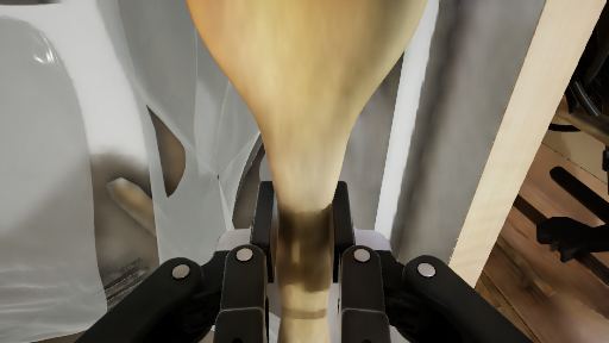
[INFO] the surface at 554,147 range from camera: 86.5 centimetres
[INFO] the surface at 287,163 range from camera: 12.0 centimetres
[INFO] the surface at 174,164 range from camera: 15.9 centimetres
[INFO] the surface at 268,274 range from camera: 12.4 centimetres
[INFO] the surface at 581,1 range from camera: 8.2 centimetres
